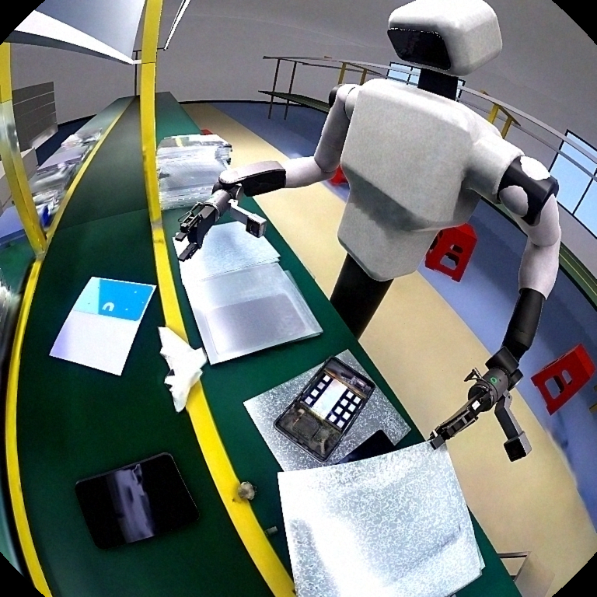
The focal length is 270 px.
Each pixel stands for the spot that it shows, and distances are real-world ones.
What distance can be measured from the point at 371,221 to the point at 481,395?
37.8 cm

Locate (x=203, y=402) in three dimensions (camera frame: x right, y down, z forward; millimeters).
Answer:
(-170, 185, 436)

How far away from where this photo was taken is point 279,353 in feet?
1.767

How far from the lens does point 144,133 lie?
54.2 centimetres

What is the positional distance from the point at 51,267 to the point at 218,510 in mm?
785

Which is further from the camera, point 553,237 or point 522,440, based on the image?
point 553,237

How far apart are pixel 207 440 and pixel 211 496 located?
0.097 metres

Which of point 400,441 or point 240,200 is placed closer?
point 400,441

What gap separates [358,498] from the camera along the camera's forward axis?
268 mm

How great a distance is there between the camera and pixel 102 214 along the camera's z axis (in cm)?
77.2

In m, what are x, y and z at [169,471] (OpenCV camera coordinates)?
(-0.203, 0.273, 0.331)

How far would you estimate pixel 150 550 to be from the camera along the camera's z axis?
23.7 centimetres

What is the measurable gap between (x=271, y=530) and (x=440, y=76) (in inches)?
29.66

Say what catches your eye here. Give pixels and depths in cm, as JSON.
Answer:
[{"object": "black phone", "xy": [165, 499], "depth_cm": 29.8}, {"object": "yellow post", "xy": [151, 174], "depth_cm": 63.9}, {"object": "blue white sheet", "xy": [79, 340], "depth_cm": 44.9}, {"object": "crumpled white scrap", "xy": [187, 369], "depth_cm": 46.4}, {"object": "blue film", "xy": [106, 295], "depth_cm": 54.3}]

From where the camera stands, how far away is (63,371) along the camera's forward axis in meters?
0.395

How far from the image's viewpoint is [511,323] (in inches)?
17.12

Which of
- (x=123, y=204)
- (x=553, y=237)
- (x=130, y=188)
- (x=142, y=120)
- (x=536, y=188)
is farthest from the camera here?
(x=130, y=188)

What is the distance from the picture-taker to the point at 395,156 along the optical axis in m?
0.371
